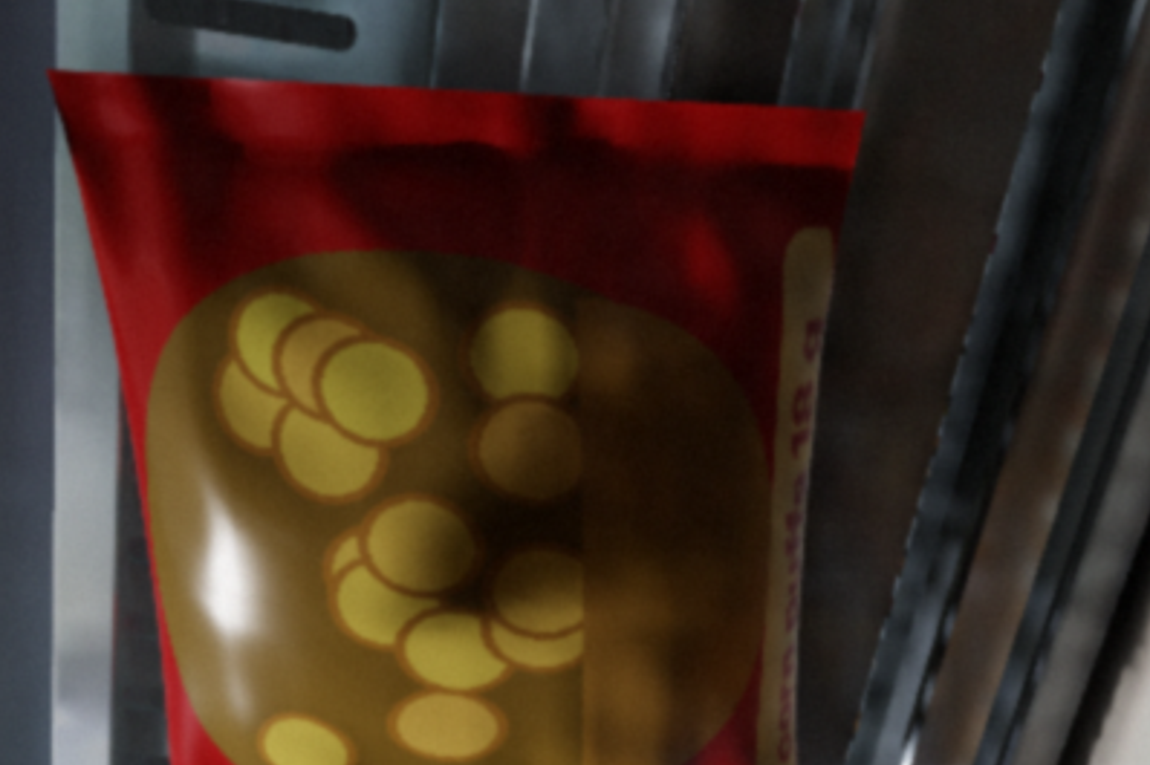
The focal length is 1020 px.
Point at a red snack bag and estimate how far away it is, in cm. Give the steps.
Location: (564, 561)
Edges: (139, 493), (803, 526)
Apparent span = sqrt((803 - 139)**2 + (526 - 493)**2) = 665 px
True span ~ 7.1 cm
Distance from the camera = focal length * true span / apparent span = 1020 * 7.1 / 665 = 10.9 cm
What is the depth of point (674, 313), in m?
0.102
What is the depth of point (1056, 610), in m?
0.164
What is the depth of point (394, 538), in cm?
9.8
